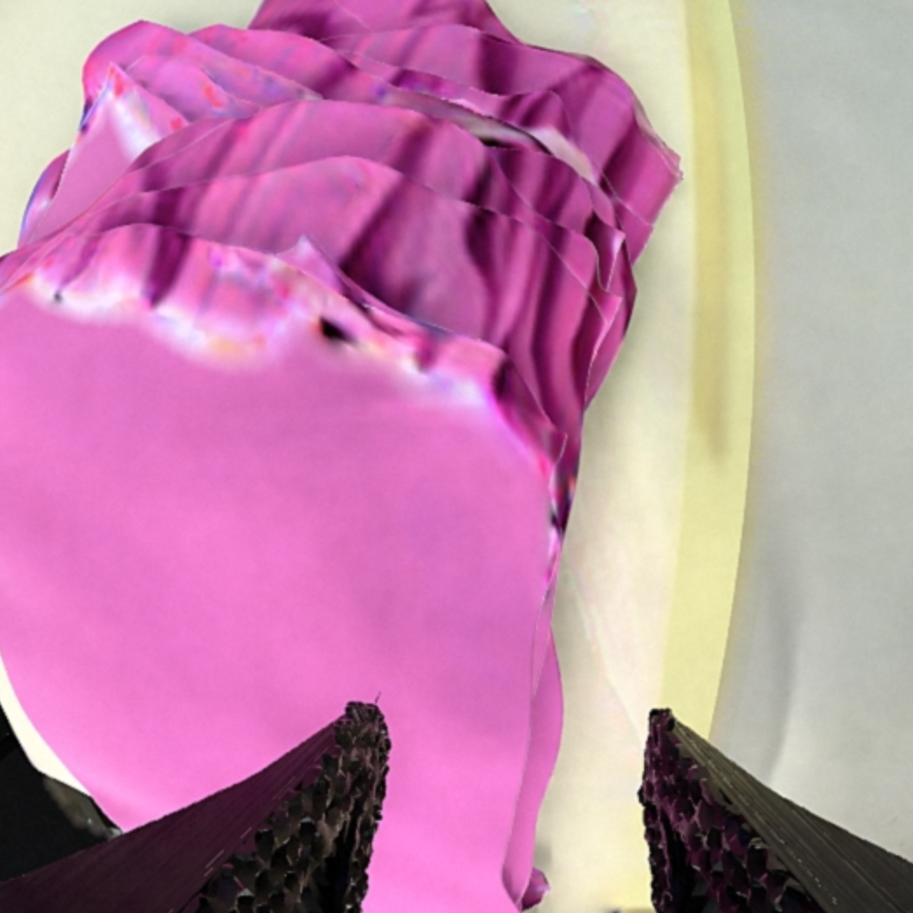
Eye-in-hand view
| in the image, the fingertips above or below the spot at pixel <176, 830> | above |
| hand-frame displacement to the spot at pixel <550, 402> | right: 0.3 inches, then up: 2.2 inches, then forward: 1.3 inches |
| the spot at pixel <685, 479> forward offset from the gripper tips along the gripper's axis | 2.0 inches |
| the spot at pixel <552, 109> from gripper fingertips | 5.1 inches |
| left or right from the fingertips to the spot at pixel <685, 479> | right |
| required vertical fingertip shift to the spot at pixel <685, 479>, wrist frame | up: 1.4 inches |
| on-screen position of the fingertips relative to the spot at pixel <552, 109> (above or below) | below |
